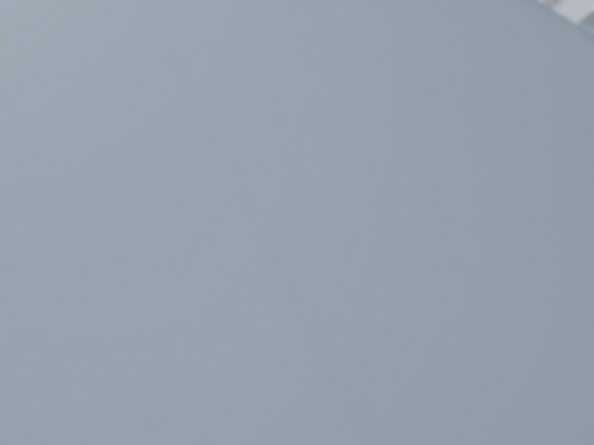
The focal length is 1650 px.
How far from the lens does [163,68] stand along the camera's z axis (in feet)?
1.054

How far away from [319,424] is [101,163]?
0.070 meters

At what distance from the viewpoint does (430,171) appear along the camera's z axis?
0.300 m

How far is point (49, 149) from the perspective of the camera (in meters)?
0.312

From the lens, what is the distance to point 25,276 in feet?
0.970

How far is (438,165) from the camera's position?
11.85 inches

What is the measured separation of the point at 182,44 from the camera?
32.4cm

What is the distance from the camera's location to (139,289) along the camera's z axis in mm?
292

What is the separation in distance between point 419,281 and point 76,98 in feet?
0.259

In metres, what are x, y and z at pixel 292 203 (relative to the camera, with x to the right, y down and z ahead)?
(-0.001, -0.003, 0.299)

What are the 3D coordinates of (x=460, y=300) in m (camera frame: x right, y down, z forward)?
(0.027, 0.013, 0.284)

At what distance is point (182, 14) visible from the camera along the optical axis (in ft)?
1.079

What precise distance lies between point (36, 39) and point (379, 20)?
69mm

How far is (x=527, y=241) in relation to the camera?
11.40 inches

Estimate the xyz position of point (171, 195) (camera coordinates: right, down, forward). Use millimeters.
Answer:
(-23, -5, 303)
